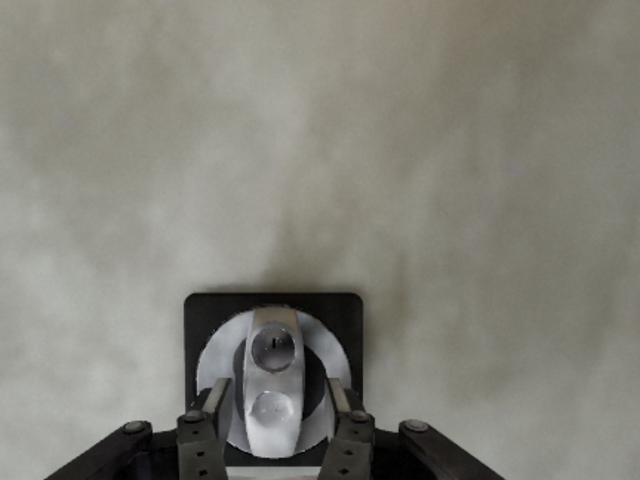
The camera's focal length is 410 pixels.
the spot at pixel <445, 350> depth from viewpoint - 206 mm.
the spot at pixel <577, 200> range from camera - 210 mm.
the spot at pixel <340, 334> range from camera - 196 mm.
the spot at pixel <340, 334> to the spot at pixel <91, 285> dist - 124 mm.
